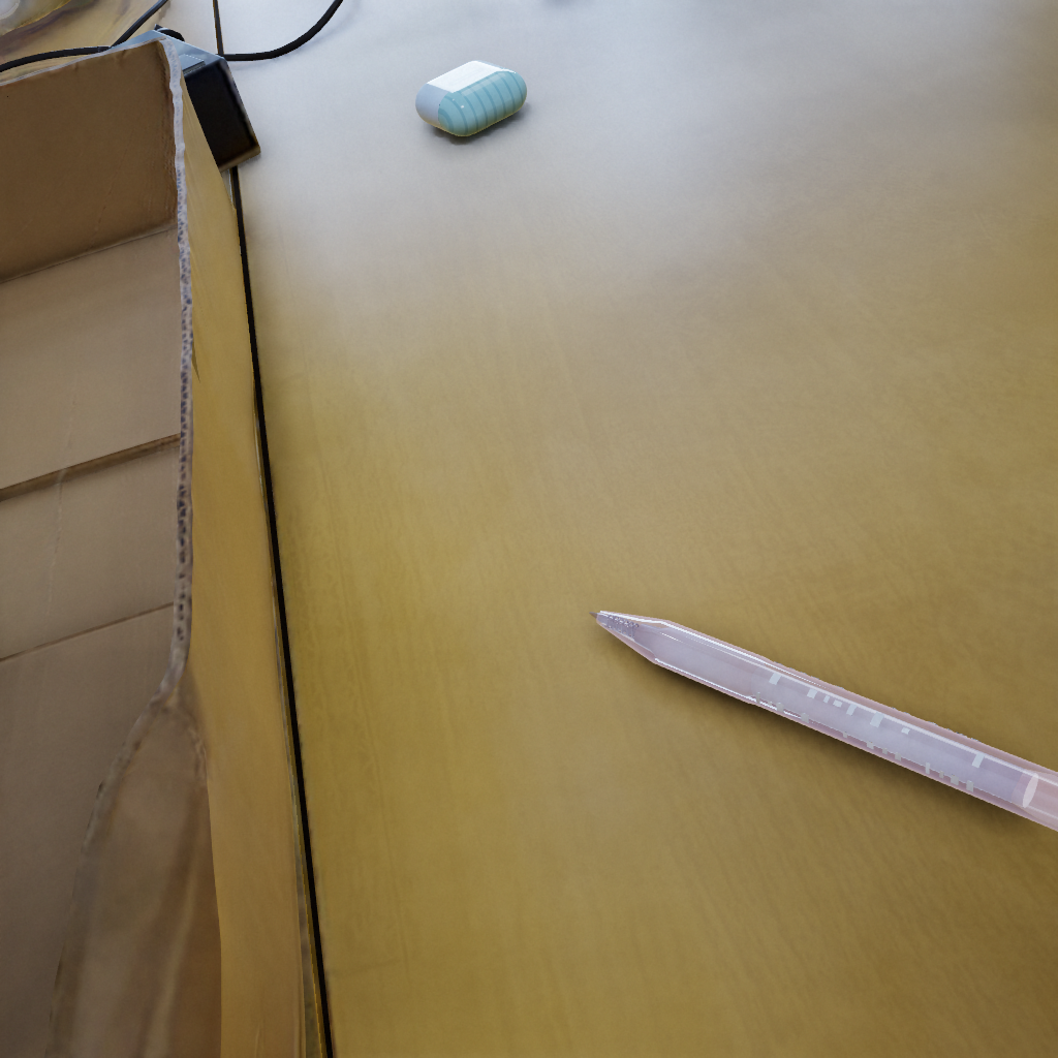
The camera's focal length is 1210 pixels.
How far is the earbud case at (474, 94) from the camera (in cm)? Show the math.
Real span ≈ 4.8 cm
Edges: (424, 120), (518, 73)
Span in pixels = √((518 - 424)² + (120 - 73)²) = 105 px
Distance from the camera = focal length · real span / span in pixels = 1210 · 4.8 / 105 = 55.3 cm
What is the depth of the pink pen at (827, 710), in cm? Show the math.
Real span ≈ 1.1 cm
Edges: (819, 731), (838, 686)
Span in pixels = √((838 - 819)² + (731 - 686)²) = 49 px
Distance from the camera = focal length · real span / span in pixels = 1210 · 1.1 / 49 = 27.2 cm
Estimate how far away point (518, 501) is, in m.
0.35
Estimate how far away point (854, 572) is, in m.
0.30
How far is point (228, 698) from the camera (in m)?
0.24
